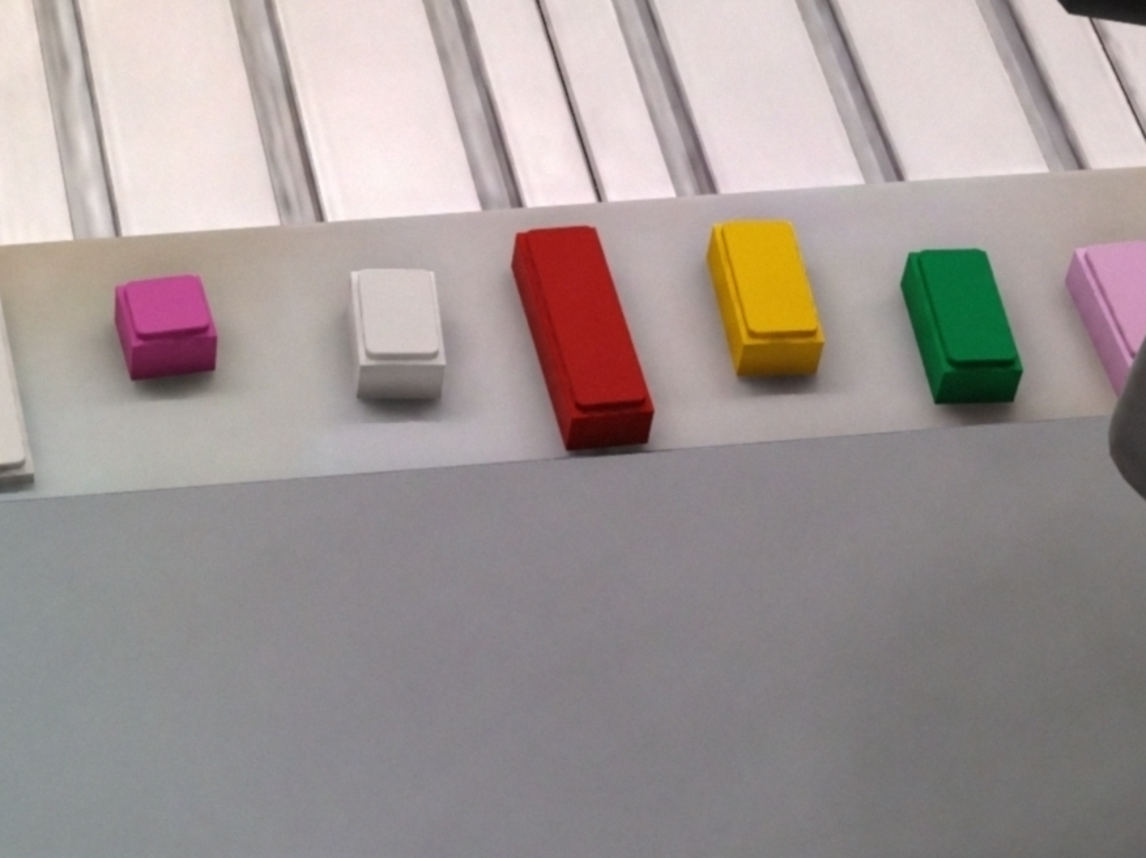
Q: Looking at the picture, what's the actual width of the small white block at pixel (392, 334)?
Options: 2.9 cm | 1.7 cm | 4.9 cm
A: 1.7 cm
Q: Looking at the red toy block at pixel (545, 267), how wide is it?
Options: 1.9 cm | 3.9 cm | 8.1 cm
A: 1.9 cm
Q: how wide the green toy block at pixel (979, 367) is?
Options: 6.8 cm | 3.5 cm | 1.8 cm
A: 1.8 cm
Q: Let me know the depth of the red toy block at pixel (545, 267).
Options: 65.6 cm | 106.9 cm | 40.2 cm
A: 65.6 cm
